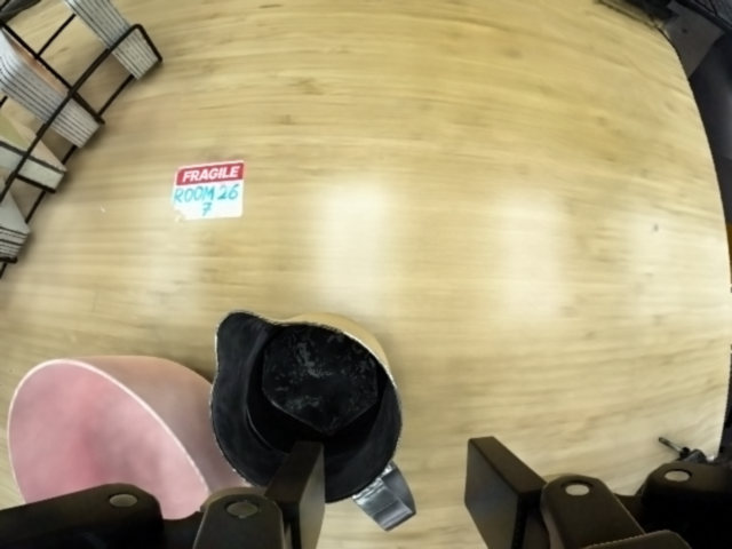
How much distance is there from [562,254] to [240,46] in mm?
272

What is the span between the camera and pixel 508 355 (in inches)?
8.01

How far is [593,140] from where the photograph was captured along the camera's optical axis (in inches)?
8.83

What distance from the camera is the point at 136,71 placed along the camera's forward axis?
201 mm

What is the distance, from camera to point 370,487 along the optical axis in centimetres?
11.6

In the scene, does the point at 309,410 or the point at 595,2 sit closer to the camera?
the point at 309,410

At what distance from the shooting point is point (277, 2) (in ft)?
0.747

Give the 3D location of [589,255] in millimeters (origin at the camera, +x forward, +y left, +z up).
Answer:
(213, -152, 13)

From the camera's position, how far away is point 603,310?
20.9cm

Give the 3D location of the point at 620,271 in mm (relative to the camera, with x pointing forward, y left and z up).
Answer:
(213, -181, 2)

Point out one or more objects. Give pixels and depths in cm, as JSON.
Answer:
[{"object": "black wire book rack", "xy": [82, 104], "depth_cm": 17.5}, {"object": "silver container", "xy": [278, 395], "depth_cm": 19.0}, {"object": "white book", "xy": [104, 16], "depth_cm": 14.3}]

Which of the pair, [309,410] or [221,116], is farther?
[221,116]

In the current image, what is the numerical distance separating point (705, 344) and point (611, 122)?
8.16 inches

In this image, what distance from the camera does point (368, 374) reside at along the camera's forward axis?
19.3 cm

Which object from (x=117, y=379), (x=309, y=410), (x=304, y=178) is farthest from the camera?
(x=304, y=178)

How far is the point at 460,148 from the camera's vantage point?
21.7cm

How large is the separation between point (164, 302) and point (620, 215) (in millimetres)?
318

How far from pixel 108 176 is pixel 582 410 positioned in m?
0.367
